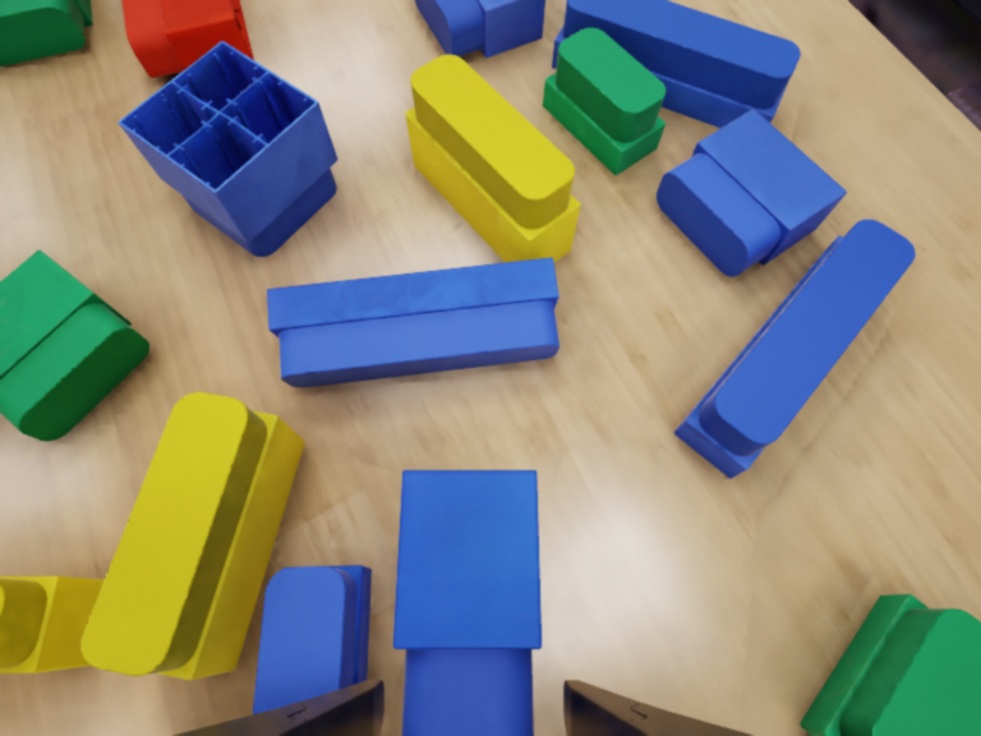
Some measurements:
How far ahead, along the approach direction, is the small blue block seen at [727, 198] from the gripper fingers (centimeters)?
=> 12.4
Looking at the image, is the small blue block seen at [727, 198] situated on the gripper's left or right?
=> right
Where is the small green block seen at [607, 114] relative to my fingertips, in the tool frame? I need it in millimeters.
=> right 63 / up 214 / forward 144
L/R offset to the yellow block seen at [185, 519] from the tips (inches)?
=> left 3.8
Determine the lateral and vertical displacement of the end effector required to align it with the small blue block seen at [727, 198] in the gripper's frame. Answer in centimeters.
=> right 11.6 / up 16.7
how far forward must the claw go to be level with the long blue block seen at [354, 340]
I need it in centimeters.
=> 9.9
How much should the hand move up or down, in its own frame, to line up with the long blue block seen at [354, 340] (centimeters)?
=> up 9.9
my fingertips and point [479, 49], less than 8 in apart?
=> No
